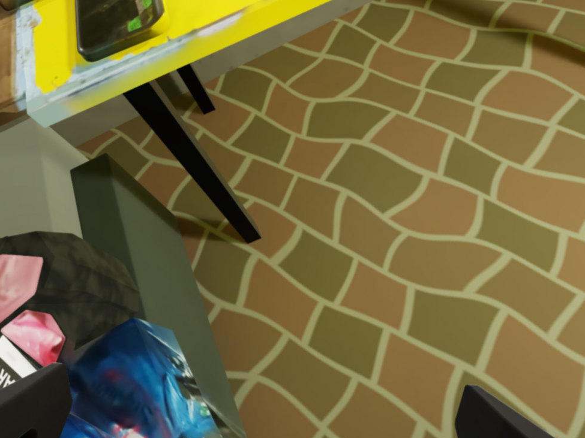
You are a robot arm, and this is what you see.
- Would you say pixel column 498, row 192 sits under 30 in away from the camera?
- no
- Guess how far the pink angular wrapper at column 10, row 283 is from the lens. Use inches.
- roughly 21.5 in
- how far is pixel column 285, row 199 from the pink angular wrapper at column 10, row 283 in real life
Use inches.
- roughly 27.6 in
- How far is it from pixel column 434, row 136 over to pixel column 276, row 317? Use inches.
- roughly 24.8 in
- How far does pixel column 276, row 317 lie from the point of view of this shot? Use inches.
- roughly 39.6 in
- If you measured straight from pixel column 276, row 241 to pixel column 51, row 329 with a ruler, what would you get? Use inches.
- roughly 23.7 in
- Not the pixel distance, the real one: how far is pixel column 525, row 89 from pixel column 498, row 192? Use inches.
- roughly 12.7 in
- Am I right that pixel column 51, row 329 is closer to the camera than pixel column 276, row 241, or not?
- yes
